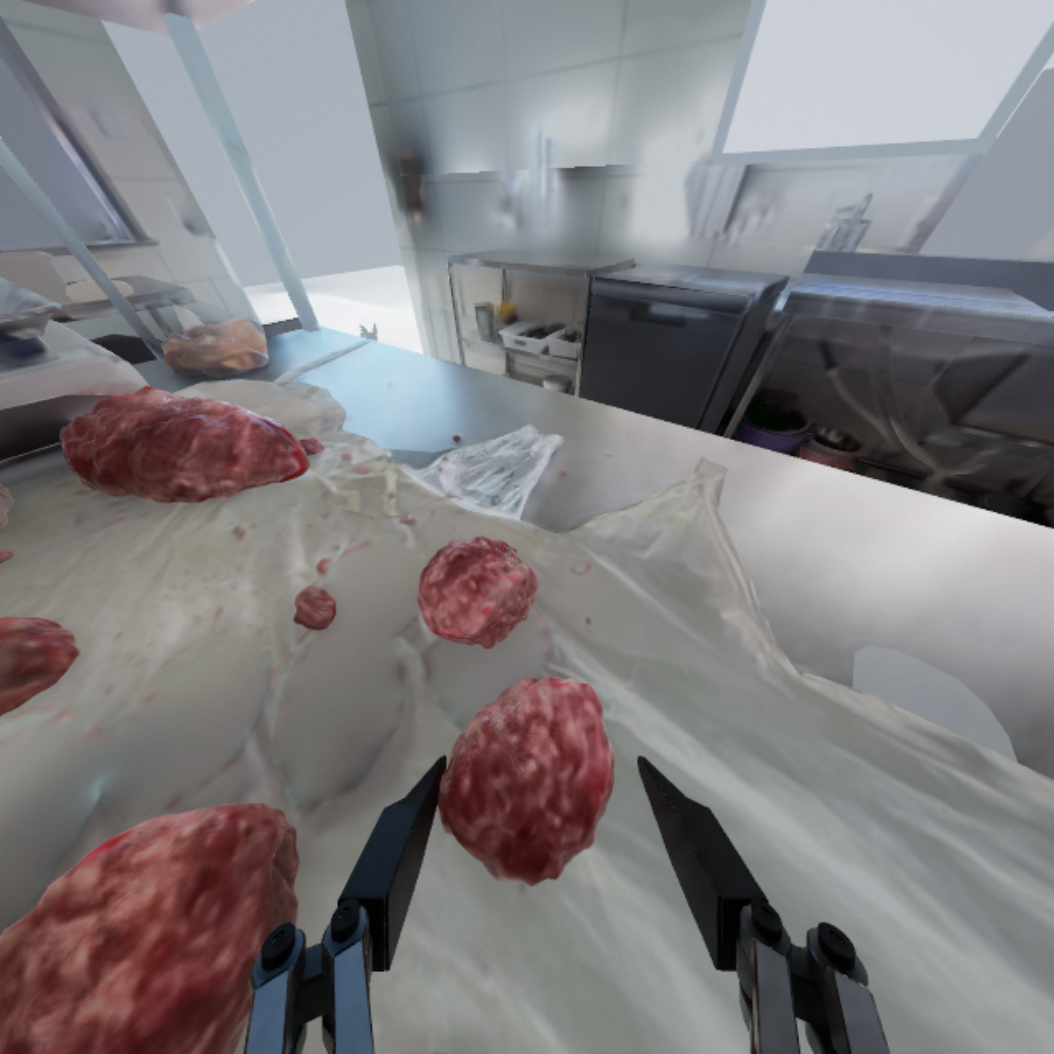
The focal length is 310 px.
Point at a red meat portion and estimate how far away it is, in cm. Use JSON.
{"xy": [514, 819], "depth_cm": 11.2}
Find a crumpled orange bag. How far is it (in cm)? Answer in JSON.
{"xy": [198, 349], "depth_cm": 51.9}
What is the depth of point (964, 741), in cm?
16.9
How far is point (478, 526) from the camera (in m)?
0.281
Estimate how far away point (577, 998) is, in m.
0.115
